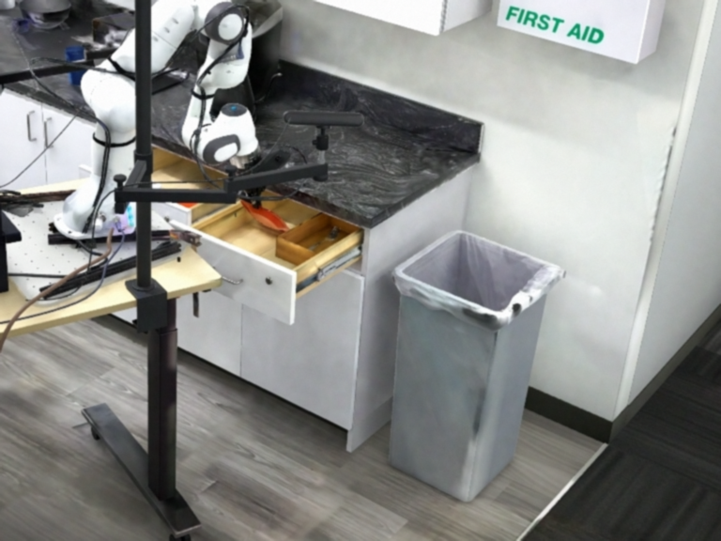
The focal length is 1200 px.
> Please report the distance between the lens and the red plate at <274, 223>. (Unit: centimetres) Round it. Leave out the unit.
349
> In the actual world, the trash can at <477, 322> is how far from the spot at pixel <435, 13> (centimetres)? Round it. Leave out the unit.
87
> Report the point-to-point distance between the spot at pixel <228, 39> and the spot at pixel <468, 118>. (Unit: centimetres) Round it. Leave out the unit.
107
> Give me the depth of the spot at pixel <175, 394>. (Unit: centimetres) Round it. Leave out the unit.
326
